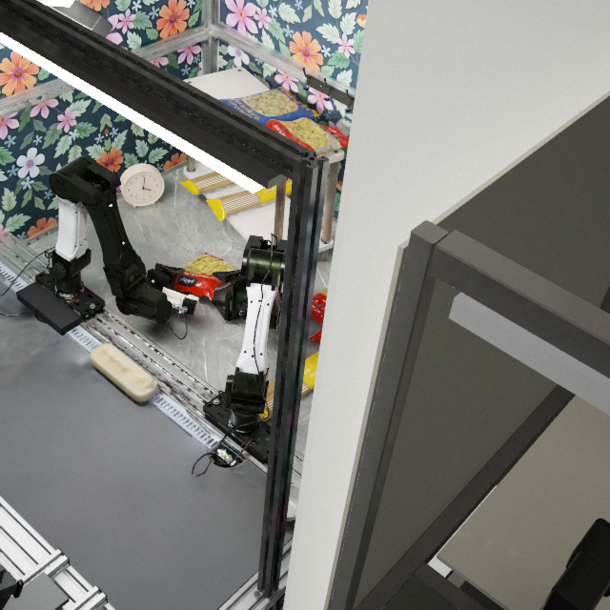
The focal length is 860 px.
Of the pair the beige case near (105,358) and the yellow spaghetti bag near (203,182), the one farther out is the yellow spaghetti bag.
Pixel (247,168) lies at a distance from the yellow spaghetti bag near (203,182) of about 143 centimetres.
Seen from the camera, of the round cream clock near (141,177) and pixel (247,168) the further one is the round cream clock near (141,177).
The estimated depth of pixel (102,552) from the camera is 167 centimetres.
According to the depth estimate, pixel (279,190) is 210 centimetres from the camera.
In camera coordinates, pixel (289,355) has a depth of 118 centimetres.
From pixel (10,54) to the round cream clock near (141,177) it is 50 centimetres.
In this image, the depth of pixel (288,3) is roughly 228 centimetres.
